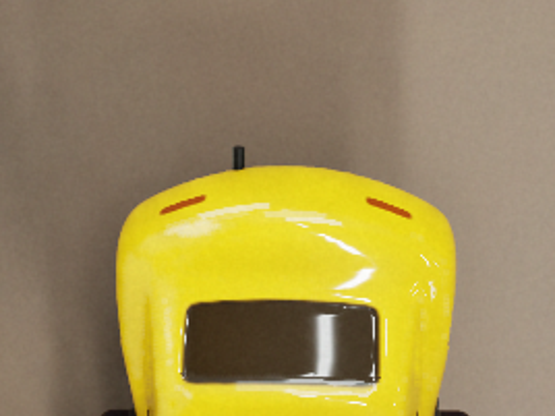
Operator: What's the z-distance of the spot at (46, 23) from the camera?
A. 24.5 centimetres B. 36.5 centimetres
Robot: A.
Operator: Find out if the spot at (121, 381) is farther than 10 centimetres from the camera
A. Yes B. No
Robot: A.
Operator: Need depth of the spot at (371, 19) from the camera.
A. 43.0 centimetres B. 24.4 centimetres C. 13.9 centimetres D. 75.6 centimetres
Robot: B.
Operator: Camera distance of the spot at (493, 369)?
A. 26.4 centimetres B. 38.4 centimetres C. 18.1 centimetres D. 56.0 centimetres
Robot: A.
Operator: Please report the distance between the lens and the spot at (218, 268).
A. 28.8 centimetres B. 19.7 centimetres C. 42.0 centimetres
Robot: B.
